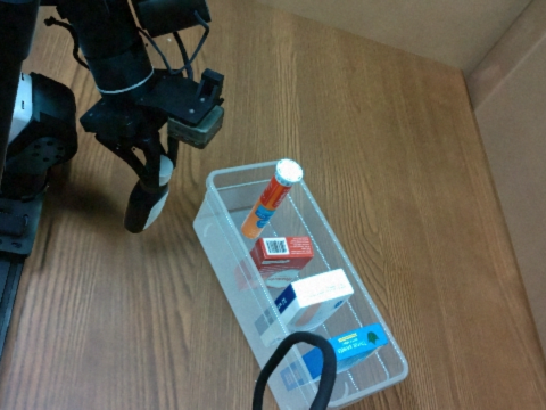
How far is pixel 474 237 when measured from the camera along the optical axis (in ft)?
3.704

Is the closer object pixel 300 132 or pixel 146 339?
pixel 146 339

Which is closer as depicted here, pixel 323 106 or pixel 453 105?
pixel 323 106

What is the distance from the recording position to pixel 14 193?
2.548ft

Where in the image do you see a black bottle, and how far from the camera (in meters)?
[146, 211], 0.771 meters

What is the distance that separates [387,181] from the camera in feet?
3.692

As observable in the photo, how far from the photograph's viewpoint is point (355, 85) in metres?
1.243

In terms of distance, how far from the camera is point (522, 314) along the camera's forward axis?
1068 millimetres

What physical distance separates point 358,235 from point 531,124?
0.384m

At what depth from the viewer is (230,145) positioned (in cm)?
103.5

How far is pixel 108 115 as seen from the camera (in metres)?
0.666

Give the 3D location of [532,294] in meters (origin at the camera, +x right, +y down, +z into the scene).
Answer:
(0.399, 0.137, 1.087)

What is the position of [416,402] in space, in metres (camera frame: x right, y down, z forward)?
(0.184, 0.252, 0.897)

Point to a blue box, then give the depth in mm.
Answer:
(367, 338), 780 mm

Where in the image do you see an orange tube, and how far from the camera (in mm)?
(263, 205), 887 mm

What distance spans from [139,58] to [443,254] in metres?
0.614

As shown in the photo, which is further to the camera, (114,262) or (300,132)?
(300,132)

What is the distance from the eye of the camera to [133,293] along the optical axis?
82.7 centimetres

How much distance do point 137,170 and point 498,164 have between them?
741mm

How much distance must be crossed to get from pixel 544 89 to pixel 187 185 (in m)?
0.629
